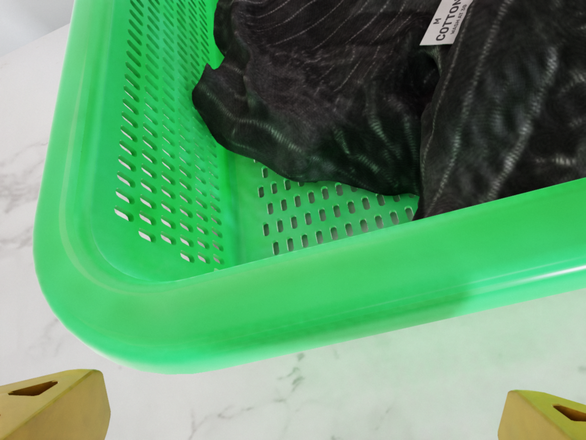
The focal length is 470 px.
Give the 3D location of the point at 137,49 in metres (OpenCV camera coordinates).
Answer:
(-0.072, -0.078, 0.218)

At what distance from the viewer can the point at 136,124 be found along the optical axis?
195mm

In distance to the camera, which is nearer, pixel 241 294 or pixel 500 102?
pixel 241 294

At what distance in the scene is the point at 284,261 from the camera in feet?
0.384

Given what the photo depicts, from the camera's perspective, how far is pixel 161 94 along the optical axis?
223mm

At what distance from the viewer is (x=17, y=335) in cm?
25.3

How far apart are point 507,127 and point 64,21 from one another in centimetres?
38.0

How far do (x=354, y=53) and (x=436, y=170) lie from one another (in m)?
0.074

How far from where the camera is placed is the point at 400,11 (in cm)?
21.3

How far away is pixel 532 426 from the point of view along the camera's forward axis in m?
0.080

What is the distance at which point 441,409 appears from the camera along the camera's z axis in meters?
0.184

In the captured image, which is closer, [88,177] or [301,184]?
[88,177]

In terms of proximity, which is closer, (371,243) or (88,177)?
(371,243)

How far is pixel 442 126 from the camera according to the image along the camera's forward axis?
172 mm

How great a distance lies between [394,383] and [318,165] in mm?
103

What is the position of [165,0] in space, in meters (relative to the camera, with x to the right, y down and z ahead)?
(-0.073, -0.126, 0.271)

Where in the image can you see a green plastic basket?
[94,250]

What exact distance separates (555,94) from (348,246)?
0.343ft
